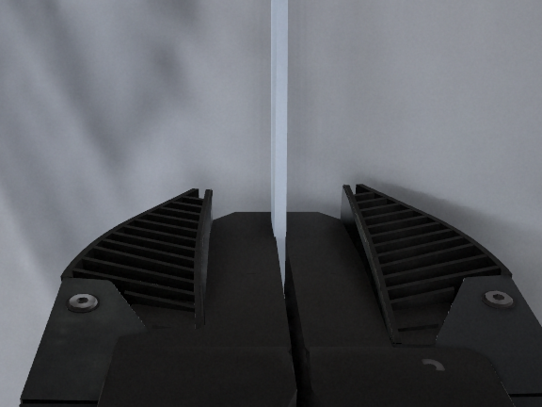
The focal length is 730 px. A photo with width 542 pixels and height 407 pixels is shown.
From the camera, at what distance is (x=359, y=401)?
0.321ft

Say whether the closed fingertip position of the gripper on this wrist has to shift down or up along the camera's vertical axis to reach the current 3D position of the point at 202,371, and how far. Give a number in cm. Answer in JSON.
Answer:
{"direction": "down", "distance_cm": 1.7}

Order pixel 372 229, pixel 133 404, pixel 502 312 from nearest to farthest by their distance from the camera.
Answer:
pixel 133 404 → pixel 502 312 → pixel 372 229

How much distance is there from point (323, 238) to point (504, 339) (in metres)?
0.05

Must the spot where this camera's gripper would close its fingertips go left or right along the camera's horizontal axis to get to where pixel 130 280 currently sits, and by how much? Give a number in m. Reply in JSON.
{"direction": "left", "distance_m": 0.026}

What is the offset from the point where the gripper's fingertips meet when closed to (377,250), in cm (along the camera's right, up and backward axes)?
(1.9, -0.2, 3.3)

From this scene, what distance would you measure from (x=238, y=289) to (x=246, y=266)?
0.036 feet

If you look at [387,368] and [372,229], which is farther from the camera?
[372,229]

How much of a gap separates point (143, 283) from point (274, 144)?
4.6 centimetres

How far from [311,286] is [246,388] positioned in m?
0.04

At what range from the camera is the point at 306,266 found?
0.462 ft

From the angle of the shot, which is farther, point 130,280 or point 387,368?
point 130,280

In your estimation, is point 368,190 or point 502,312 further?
point 368,190

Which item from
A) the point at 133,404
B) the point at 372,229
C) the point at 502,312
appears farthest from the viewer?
the point at 372,229

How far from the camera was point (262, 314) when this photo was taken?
12.1 cm

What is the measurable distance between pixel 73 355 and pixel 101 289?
0.02 meters

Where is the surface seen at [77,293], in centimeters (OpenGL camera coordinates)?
(-3.3, -1.5, -12.2)

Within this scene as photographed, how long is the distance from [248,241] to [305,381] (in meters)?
0.05

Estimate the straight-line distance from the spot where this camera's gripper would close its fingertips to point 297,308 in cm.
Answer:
5.0

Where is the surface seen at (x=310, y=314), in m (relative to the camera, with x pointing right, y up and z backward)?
(0.007, -0.018, -0.121)

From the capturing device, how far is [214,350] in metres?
0.11

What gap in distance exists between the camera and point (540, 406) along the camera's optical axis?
0.10 metres

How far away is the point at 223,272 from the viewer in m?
0.14

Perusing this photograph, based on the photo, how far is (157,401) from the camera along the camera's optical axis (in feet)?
0.32

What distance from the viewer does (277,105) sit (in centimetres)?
15.5

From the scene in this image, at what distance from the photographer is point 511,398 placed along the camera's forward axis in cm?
10.2

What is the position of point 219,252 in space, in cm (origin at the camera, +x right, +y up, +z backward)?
(-1.0, -1.0, -14.6)
